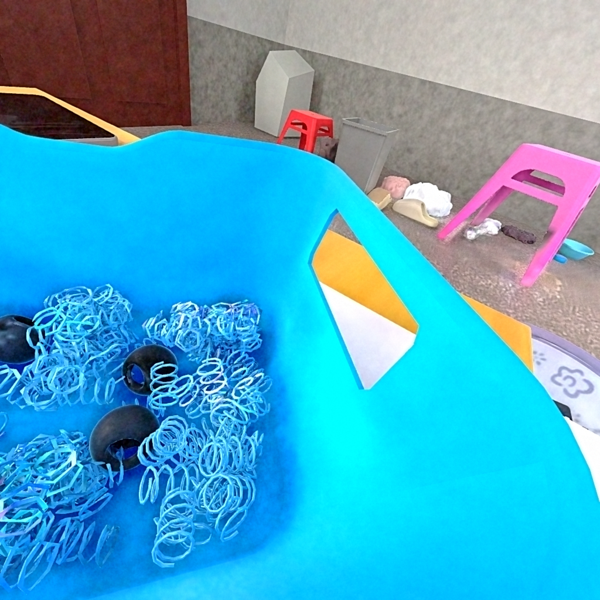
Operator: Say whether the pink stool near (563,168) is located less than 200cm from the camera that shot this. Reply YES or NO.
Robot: YES
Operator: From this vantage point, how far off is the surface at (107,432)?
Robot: about 6.6cm
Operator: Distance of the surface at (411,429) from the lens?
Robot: about 4.5cm
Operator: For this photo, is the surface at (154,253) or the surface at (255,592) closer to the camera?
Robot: the surface at (255,592)
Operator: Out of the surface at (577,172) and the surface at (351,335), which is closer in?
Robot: the surface at (351,335)
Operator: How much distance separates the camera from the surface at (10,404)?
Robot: about 8.1cm
